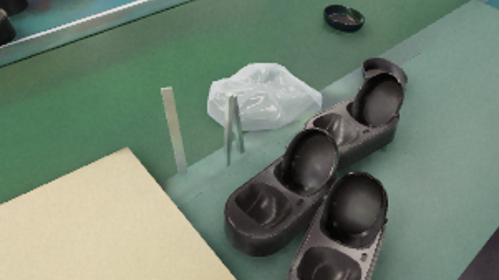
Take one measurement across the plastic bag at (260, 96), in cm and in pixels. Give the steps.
True size ≈ 18.8 cm
Edge pixels: (208, 96), (321, 96)
Apparent size = 321 − 208 = 113 px
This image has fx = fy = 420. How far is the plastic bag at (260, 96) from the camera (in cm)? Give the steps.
Distance = focal length × true size ÷ apparent size = 420 × 18.8 ÷ 113 = 69.9 cm
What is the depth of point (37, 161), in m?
0.610
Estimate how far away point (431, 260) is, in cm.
53.8
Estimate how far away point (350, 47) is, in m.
0.881
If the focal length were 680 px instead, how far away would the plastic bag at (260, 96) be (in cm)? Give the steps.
Distance = focal length × true size ÷ apparent size = 680 × 18.8 ÷ 113 = 113.1 cm
